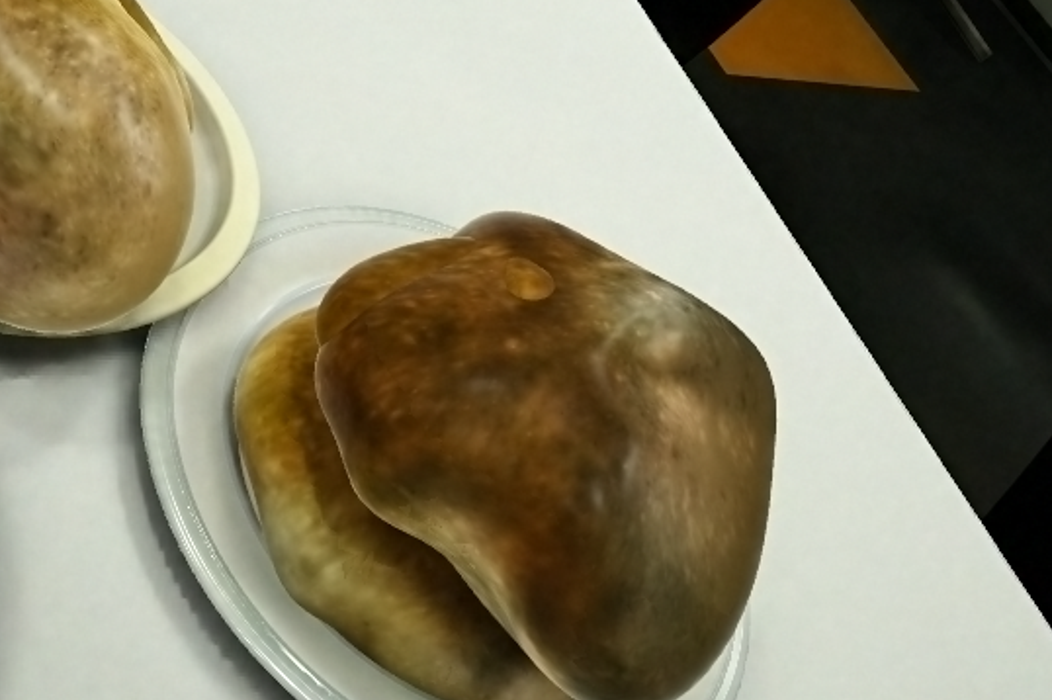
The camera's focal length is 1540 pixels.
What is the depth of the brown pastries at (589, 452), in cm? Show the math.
True size: about 12.1 cm
Opposite edges: (380, 254), (746, 600)
Size in the image = sqrt((746 - 380)^2 + (600 - 254)^2) = 504 px
Distance from the camera = focal length * true size / size in the image = 1540 * 12.1 / 504 = 37.0 cm
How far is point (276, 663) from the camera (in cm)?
34.3
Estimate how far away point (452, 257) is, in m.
0.386
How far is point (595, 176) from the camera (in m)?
0.586
